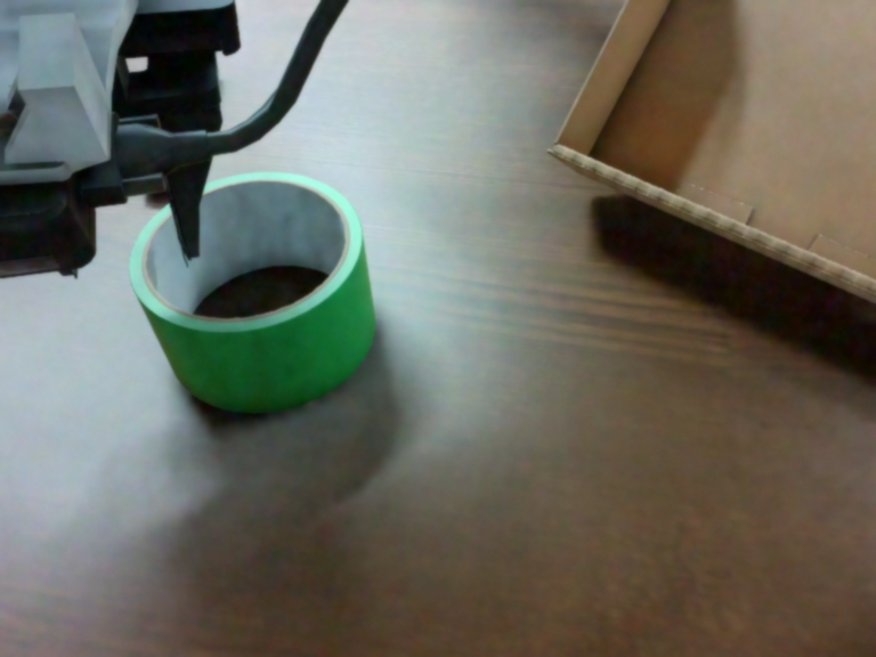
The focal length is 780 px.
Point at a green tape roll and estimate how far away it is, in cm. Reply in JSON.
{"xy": [321, 347], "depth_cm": 29.4}
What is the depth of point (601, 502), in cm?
27.9
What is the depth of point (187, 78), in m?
0.231
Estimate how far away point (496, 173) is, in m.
0.402
